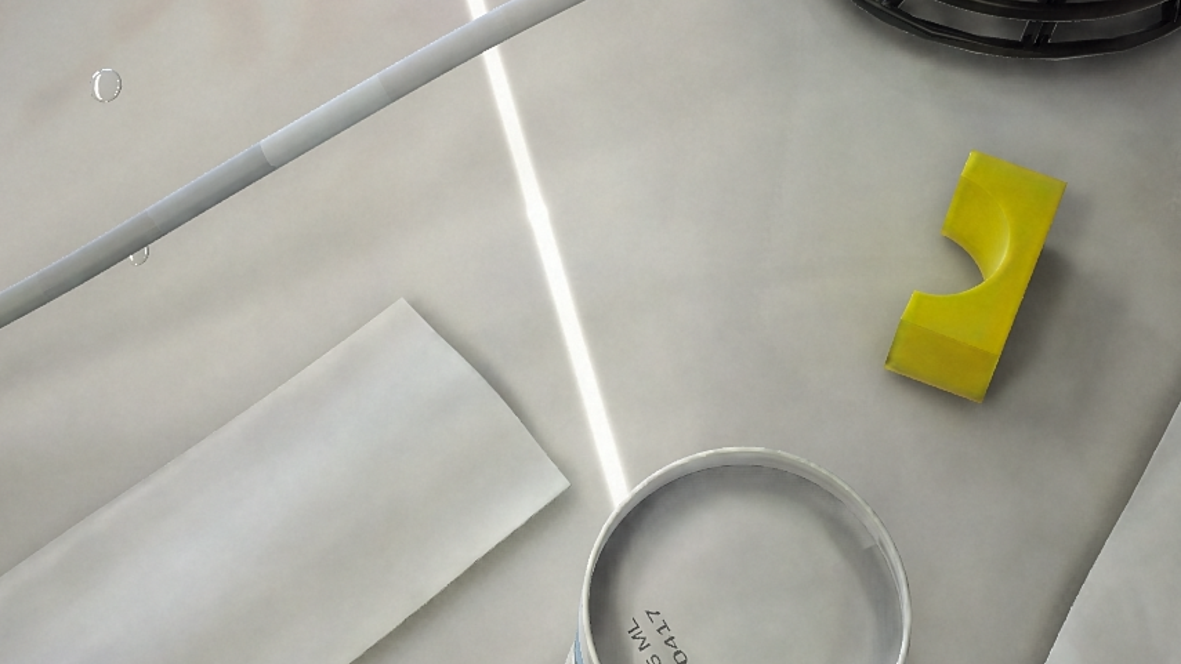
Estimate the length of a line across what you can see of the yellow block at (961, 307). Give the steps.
True size ~ 6.8 cm
Endpoints: (931, 385), (1017, 165)
Size in pixels = sqrt((1017 - 931)**2 + (385 - 165)**2) = 236 px
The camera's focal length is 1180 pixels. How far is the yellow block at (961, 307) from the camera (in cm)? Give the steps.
Distance from the camera = focal length * true size / size in pixels = 1180 * 6.8 / 236 = 34.0 cm
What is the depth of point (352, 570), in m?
0.335
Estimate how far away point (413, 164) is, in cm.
38.7
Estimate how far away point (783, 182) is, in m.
0.381
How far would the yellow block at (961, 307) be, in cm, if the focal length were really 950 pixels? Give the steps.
Distance from the camera = focal length * true size / size in pixels = 950 * 6.8 / 236 = 27.4 cm
